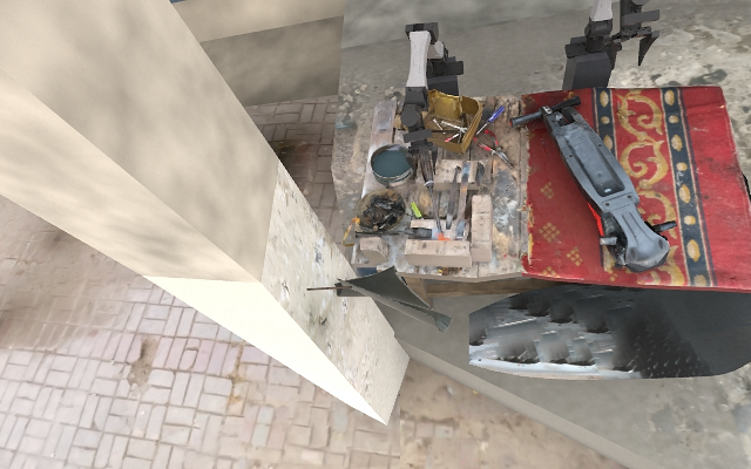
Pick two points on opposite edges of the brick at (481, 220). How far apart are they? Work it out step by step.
True size ≈ 21.7 cm
Endpoints: (481, 194), (481, 261)
Apparent size = 261 − 194 = 67 px
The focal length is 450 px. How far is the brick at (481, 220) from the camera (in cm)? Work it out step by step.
Depth = focal length × true size / apparent size = 450 × 21.7 / 67 = 145.7 cm
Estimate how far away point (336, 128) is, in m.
2.95
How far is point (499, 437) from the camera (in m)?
2.33
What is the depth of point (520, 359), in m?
1.59
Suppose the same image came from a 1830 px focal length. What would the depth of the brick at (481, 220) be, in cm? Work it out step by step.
Depth = focal length × true size / apparent size = 1830 × 21.7 / 67 = 592.7 cm
